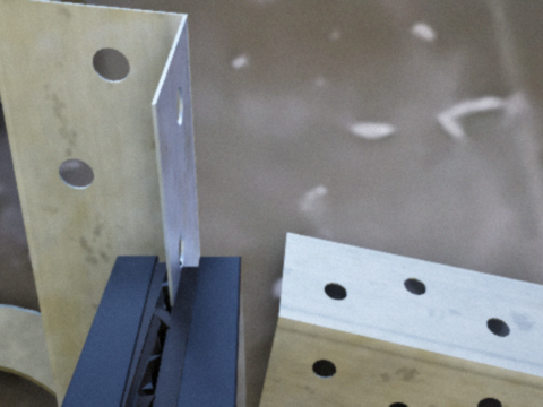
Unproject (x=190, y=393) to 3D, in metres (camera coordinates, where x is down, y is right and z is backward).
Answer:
(0.024, -0.010, -0.102)

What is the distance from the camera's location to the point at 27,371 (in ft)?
0.658

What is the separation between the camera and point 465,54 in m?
0.226

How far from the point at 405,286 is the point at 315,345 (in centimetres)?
3.4

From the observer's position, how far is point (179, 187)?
0.403 ft

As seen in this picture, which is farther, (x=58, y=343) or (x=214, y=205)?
(x=214, y=205)

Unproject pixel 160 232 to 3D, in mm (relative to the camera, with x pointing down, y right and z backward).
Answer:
(5, -20, -148)

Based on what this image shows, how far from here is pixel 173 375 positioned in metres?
0.106

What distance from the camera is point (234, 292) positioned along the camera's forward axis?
0.120 meters

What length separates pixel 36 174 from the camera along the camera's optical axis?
14.1 cm

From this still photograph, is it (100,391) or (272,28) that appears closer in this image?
(100,391)

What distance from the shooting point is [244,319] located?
0.211 metres

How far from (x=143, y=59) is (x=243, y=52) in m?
0.098

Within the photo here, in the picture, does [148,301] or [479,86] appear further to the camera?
[479,86]

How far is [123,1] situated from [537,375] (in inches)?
5.76

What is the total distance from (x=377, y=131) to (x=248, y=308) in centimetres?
5.9

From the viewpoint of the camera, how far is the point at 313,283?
0.657ft

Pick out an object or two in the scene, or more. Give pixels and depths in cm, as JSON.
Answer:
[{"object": "metal angle bracket", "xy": [456, 304], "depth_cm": 20.2}]
